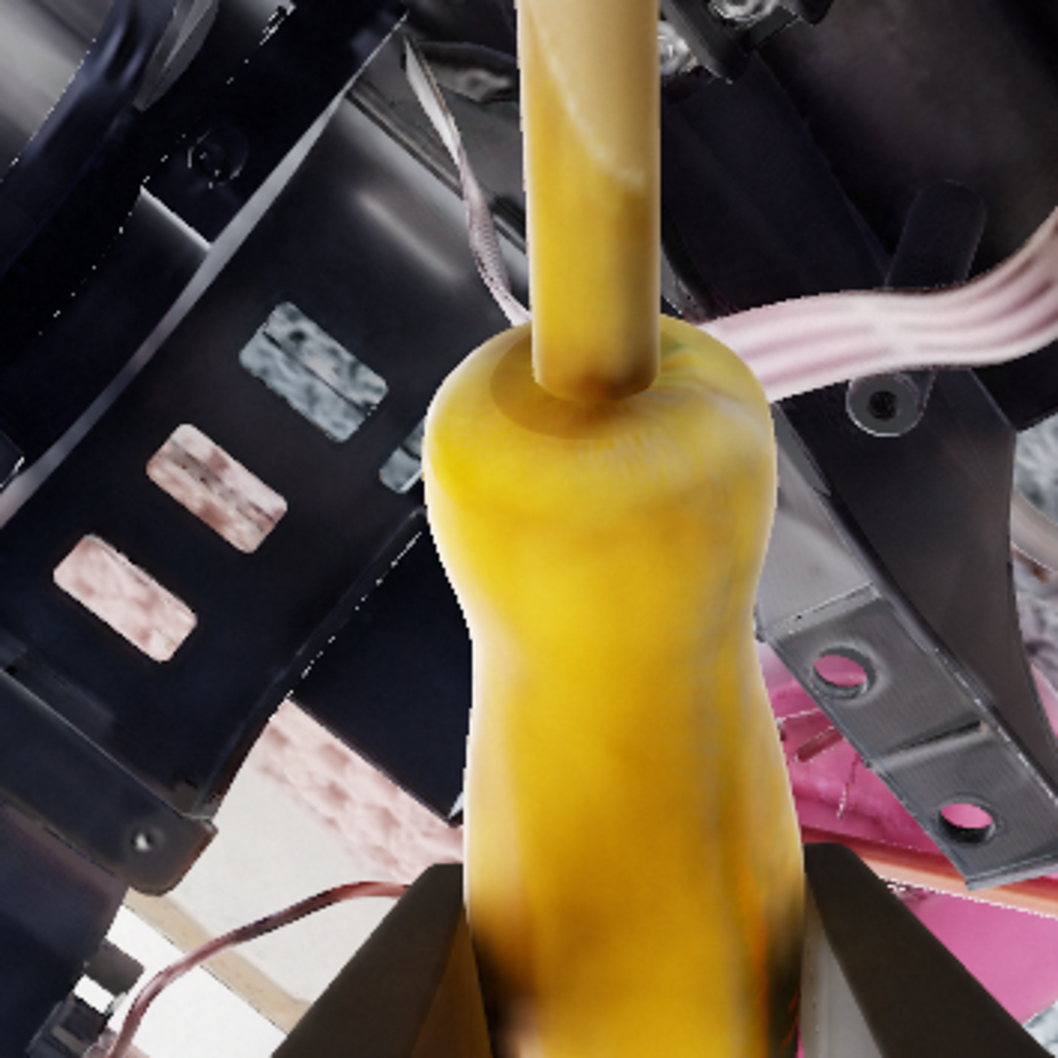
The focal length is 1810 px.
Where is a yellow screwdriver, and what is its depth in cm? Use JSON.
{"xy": [572, 883], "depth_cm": 9.2}
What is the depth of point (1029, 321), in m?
0.131
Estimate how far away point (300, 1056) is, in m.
0.085
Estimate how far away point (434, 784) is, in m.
0.338
